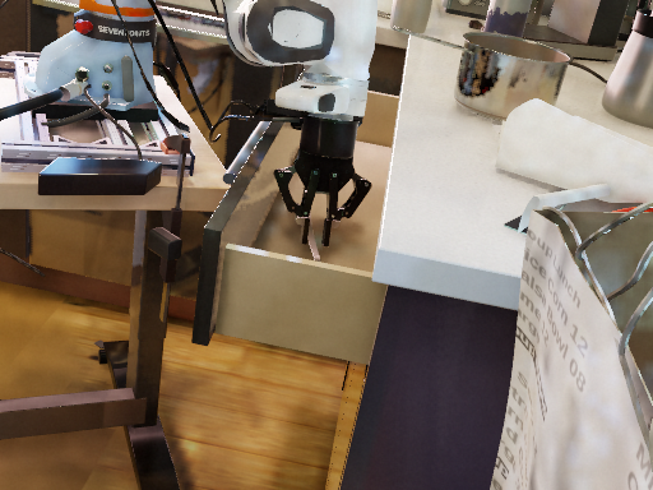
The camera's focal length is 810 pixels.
Seen from the camera, the steel saucepan located at x=508, y=75 lies at a depth of 1.19 meters.
For the spot at pixel x=190, y=156 versus the spot at pixel x=258, y=366, the deeper object is the spot at pixel x=258, y=366.
Of the two, the spot at pixel x=228, y=123 and the spot at pixel x=142, y=467, the farther is the spot at pixel x=228, y=123.
The depth at the spot at pixel x=515, y=149 is 1.01 meters.
The spot at pixel x=36, y=431 is at a depth of 1.66 meters.
